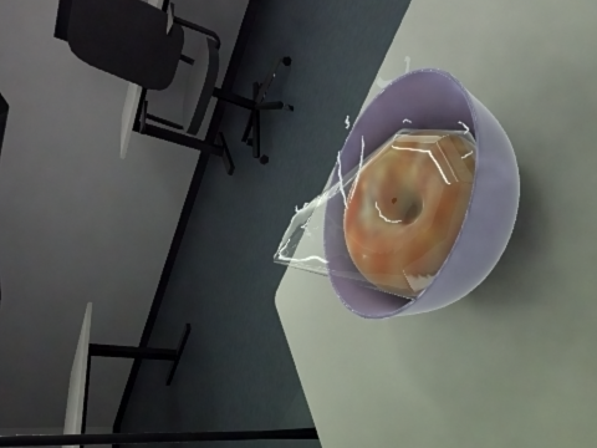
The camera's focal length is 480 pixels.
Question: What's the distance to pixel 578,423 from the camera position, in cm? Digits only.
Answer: 18.5

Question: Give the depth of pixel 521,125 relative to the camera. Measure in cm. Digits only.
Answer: 25.4

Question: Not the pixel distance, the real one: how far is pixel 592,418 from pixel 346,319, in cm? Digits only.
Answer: 21.1

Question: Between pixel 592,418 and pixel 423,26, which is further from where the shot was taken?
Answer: pixel 423,26

